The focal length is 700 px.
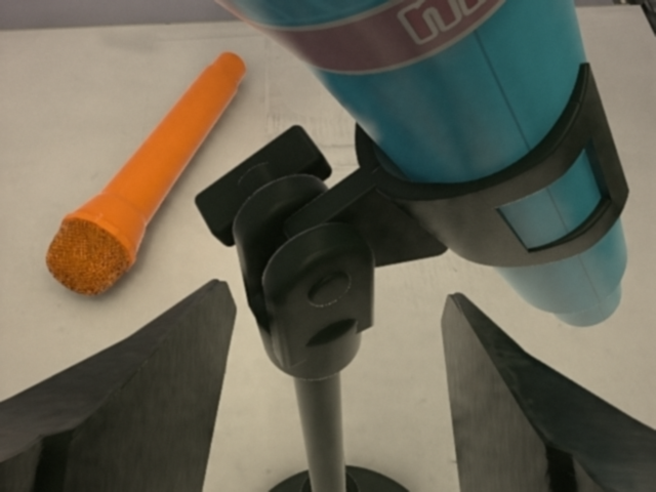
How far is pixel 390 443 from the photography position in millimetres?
398

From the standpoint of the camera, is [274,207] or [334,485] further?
[334,485]

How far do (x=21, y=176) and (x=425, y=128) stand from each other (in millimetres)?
496

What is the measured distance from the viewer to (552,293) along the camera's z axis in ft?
0.516

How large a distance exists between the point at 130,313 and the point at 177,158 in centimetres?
11.4

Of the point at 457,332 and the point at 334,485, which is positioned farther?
the point at 334,485

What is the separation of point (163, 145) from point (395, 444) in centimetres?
25.4

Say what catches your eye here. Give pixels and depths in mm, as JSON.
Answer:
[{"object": "orange microphone", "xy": [112, 214], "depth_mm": 439}]

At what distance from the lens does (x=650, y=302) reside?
451mm

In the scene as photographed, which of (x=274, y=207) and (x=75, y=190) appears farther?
(x=75, y=190)

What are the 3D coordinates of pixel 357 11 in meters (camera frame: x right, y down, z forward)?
(0.003, -0.021, 0.063)

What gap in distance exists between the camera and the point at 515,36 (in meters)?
0.077

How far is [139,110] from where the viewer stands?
56.2cm

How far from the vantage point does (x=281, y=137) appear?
12.5 cm

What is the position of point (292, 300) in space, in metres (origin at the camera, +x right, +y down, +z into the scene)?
(-0.006, 0.009, 0.110)

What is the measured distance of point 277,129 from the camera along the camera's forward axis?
1.796 ft

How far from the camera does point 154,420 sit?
10.4 centimetres

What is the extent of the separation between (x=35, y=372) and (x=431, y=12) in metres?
0.417
